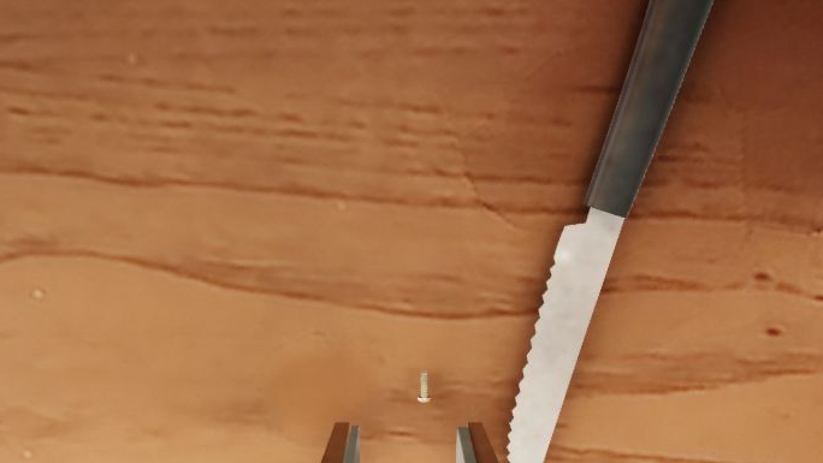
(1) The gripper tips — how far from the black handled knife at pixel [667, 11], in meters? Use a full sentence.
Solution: The black handled knife at pixel [667, 11] lies roughly 0.134 m from the fingertips.
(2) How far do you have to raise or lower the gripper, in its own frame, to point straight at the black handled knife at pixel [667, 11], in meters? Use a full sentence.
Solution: For the arm to point straight at the black handled knife at pixel [667, 11], its up/down shift in the gripper frame is 0.116 m up.
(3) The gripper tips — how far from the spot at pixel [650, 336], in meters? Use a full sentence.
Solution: The spot at pixel [650, 336] lies roughly 0.081 m from the fingertips.
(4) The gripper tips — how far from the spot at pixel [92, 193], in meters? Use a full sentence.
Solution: The spot at pixel [92, 193] lies roughly 0.116 m from the fingertips.
